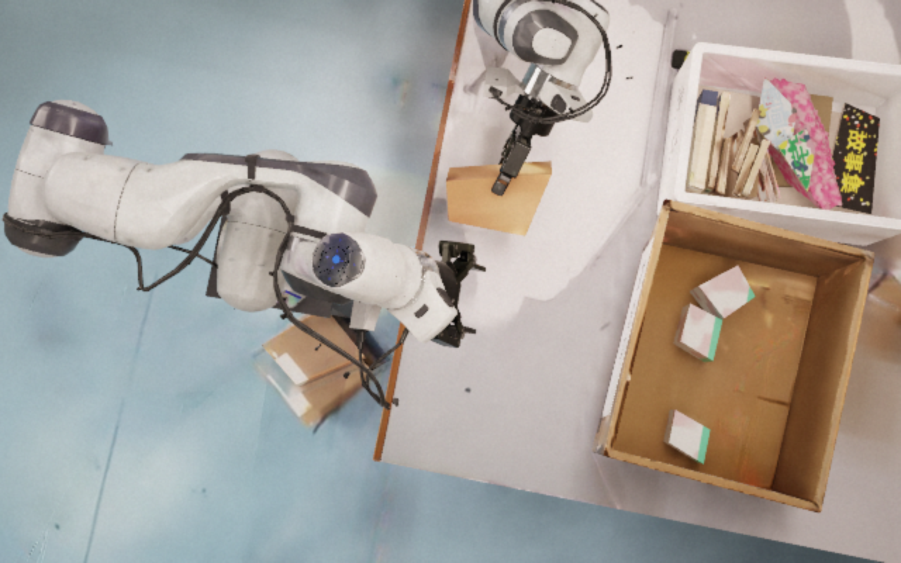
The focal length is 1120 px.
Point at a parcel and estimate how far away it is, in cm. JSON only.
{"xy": [470, 189], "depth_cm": 186.8}
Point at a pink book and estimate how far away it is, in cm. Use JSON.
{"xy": [825, 171], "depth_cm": 191.4}
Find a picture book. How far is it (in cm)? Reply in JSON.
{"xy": [780, 123], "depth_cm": 192.3}
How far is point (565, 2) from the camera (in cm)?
169.1
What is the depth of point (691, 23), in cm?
210.5
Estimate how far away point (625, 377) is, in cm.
176.5
